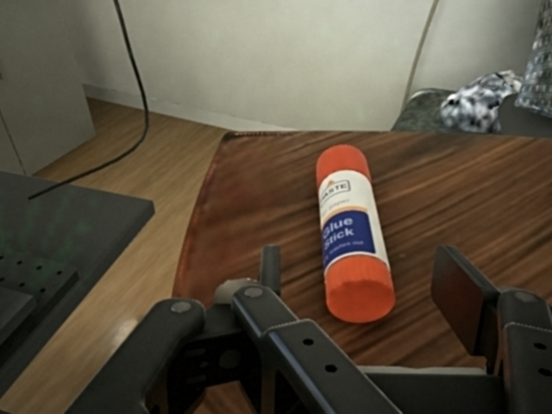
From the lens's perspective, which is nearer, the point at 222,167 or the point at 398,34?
the point at 222,167

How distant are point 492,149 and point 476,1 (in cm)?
166.9

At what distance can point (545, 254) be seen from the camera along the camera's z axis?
210 mm

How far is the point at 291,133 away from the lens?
0.305 metres

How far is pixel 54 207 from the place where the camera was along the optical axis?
572 millimetres

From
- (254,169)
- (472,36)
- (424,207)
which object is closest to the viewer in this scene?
(424,207)

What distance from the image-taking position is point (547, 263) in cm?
20.5

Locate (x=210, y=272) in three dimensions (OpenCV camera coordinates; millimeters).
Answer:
(-30, 30, 200)

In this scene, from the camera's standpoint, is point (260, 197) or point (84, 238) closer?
point (260, 197)

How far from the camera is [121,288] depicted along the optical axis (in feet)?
5.078

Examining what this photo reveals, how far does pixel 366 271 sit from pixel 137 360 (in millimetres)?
96

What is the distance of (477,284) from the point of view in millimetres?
130

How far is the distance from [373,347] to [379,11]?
1.901 meters

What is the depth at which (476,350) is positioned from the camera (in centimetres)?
13.1

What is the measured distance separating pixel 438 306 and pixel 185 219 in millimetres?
1750

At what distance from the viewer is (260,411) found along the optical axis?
4.22 inches

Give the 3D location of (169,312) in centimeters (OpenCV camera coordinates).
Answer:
(-2.6, 2.6, 10.9)
